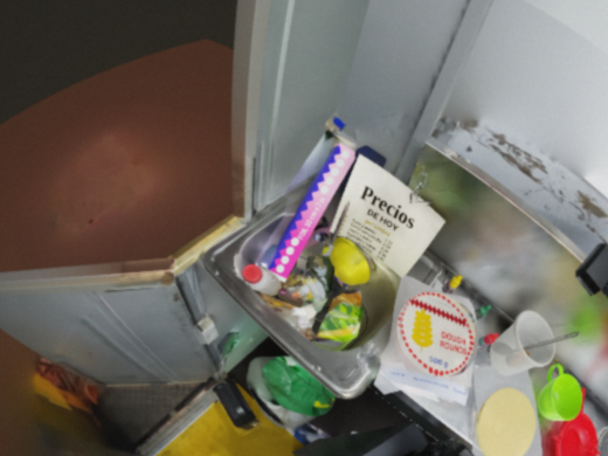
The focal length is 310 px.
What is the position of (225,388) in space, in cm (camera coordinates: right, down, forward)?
(-34.8, 67.9, 119.5)

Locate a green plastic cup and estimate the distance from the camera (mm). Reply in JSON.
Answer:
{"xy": [562, 394], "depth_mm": 458}

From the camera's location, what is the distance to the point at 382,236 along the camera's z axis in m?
0.64

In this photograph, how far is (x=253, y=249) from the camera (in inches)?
27.38

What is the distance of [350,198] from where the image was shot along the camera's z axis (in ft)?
2.14

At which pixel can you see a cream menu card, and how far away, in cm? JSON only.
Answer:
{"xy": [406, 240], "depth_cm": 61.1}

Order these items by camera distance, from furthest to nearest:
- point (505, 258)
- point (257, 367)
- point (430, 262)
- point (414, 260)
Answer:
point (257, 367) → point (430, 262) → point (414, 260) → point (505, 258)

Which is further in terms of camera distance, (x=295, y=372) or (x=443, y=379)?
(x=295, y=372)

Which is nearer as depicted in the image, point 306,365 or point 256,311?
point 306,365

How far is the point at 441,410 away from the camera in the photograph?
46.1 centimetres

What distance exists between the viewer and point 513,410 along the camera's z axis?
0.45 meters

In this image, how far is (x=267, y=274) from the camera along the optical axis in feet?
1.94

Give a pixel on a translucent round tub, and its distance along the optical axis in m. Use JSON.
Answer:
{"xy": [511, 350], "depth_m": 0.464}

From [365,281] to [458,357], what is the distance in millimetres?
277

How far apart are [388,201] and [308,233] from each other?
0.625 ft

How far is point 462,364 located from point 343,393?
21.1 centimetres

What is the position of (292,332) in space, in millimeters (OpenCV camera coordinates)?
(-21, 184, 532)

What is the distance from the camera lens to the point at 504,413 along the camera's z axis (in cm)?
44.4

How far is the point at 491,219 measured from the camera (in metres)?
0.47

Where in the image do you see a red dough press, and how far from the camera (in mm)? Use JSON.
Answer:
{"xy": [581, 441], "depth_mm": 389}

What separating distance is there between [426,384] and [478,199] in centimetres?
31.9
